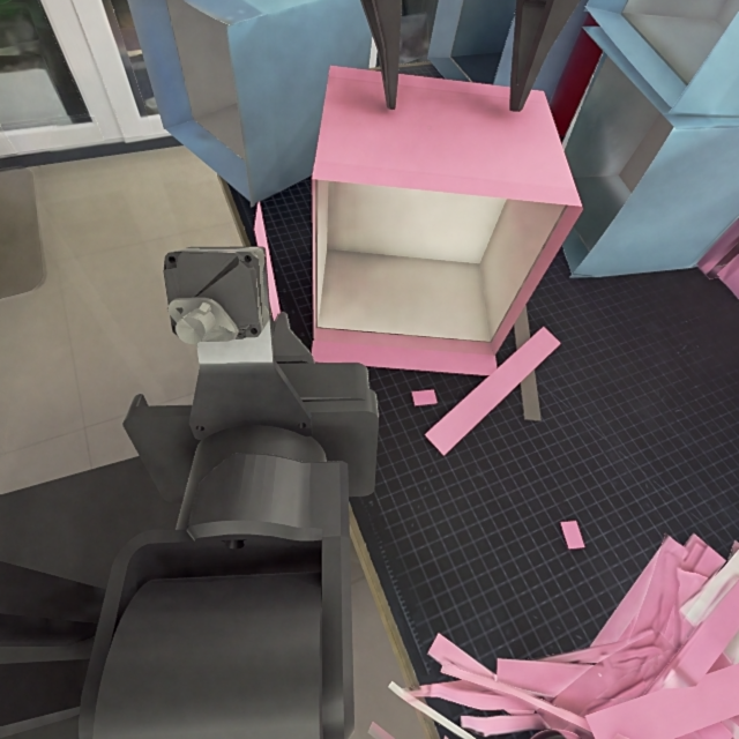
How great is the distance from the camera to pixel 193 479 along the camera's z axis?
0.571ft

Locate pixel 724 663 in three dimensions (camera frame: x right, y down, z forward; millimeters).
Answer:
(218, 180, 279)

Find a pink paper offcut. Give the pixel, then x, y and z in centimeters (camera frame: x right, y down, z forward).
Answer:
(685, 666), at (18.5, 17.5, 26.8)

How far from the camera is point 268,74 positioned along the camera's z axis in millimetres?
373

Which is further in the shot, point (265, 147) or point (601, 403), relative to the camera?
point (265, 147)

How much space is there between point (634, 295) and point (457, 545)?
1.019 ft

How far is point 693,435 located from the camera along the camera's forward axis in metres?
0.370

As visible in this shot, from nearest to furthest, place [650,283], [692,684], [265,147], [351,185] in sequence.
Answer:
[692,684] → [351,185] → [265,147] → [650,283]

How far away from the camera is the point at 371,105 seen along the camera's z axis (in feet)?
0.961

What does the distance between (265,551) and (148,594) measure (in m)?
0.036

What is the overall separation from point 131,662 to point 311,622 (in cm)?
4.8

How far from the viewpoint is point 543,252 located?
30.5 cm

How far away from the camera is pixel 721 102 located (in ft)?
1.033

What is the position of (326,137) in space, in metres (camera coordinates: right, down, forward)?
(-0.026, -0.137, 0.269)

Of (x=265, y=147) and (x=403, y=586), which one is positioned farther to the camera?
(x=265, y=147)

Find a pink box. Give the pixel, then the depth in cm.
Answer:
(419, 202), 38.7 cm

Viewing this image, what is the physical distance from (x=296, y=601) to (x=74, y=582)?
63.3cm

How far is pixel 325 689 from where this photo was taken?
128mm

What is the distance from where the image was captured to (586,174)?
53.2 cm
